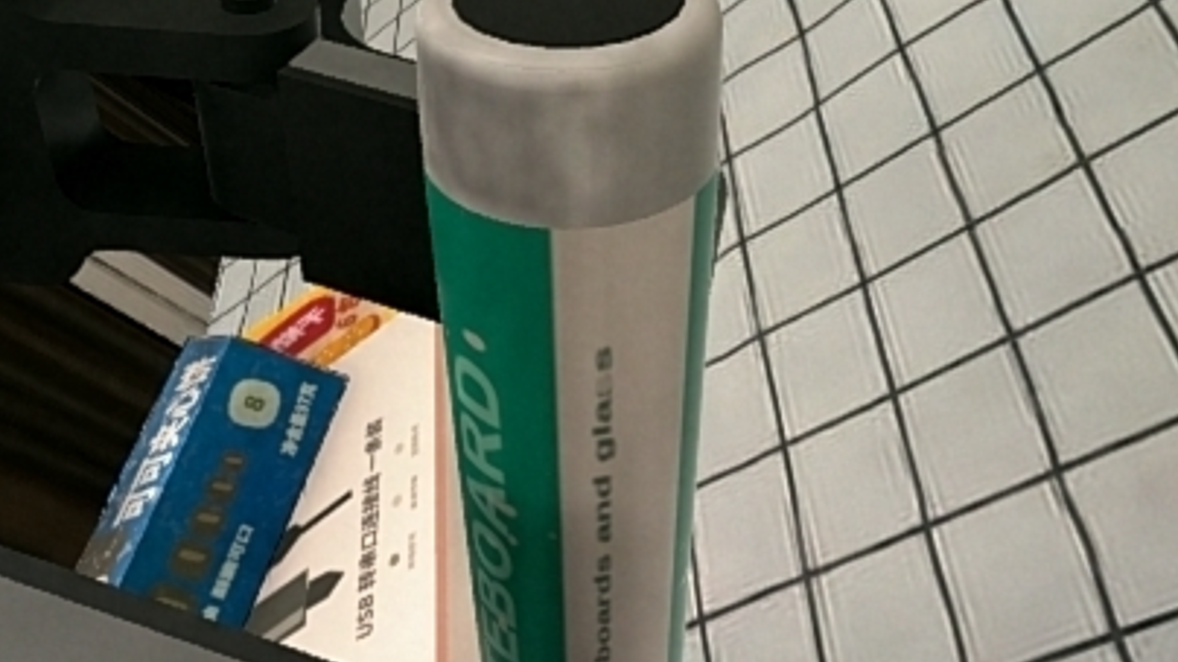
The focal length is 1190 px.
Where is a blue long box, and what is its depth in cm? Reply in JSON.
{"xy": [196, 459], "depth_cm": 45.6}
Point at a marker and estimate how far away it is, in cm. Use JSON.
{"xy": [526, 153], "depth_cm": 5.5}
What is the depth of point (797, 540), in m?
0.359
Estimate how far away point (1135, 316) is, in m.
0.323
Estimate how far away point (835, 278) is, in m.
0.405
